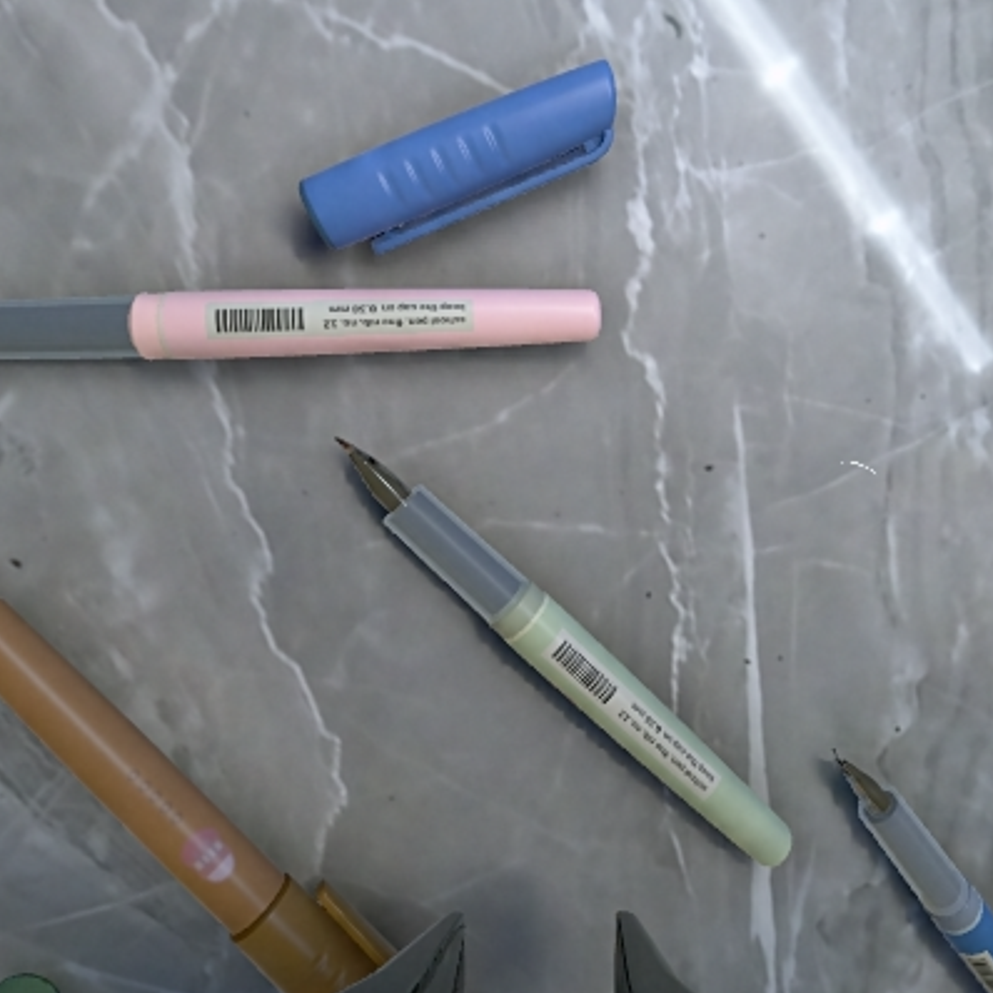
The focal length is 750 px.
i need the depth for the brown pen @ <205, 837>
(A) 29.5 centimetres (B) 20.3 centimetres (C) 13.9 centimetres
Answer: (C)
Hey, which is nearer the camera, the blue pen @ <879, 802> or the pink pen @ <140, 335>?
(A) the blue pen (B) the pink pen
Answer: (B)
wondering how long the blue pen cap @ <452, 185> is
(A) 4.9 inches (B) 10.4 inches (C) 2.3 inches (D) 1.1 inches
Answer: (C)
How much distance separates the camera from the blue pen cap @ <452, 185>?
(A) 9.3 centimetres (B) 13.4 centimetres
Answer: (B)
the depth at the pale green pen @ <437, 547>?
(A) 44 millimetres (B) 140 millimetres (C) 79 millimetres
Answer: (B)
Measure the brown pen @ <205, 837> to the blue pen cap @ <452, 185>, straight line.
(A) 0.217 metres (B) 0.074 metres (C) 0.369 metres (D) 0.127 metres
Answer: (D)
